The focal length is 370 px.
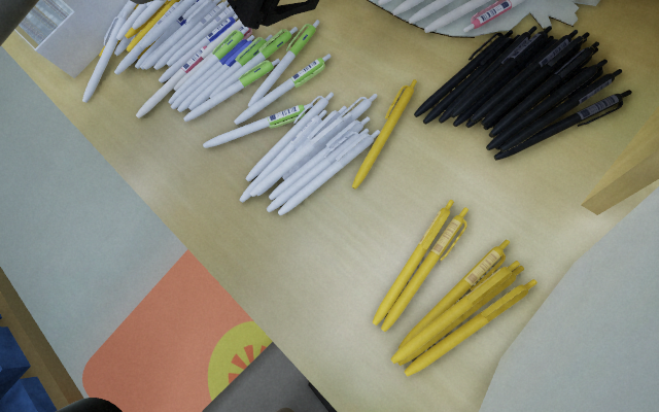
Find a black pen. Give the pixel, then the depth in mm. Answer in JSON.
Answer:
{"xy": [567, 53], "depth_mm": 378}

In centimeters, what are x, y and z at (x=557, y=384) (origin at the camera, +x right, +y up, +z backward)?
(10.7, -8.4, -17.3)

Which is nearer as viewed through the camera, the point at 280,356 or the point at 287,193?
the point at 287,193

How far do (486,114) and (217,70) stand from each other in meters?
0.337

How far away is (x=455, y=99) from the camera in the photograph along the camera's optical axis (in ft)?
1.326

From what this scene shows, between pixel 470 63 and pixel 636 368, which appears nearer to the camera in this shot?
pixel 636 368

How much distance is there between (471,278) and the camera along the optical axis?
1.126 ft

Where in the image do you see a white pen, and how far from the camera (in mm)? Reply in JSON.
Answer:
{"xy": [168, 89], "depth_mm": 500}

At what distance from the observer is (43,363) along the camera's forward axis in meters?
1.193

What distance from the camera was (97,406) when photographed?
34.5 cm

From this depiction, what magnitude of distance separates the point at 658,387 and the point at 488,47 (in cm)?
38.4

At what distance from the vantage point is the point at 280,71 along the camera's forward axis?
1.533 ft

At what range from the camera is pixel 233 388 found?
902mm

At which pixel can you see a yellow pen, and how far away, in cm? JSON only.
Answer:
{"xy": [430, 329], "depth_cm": 33.0}

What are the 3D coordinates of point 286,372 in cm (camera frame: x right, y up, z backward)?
(-10.2, -39.6, -88.2)

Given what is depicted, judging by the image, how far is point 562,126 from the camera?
367 millimetres

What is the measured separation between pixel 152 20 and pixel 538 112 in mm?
514

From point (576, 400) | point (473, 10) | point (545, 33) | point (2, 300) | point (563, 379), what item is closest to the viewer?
point (576, 400)

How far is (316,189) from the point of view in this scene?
1.350ft

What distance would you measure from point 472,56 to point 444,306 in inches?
10.70
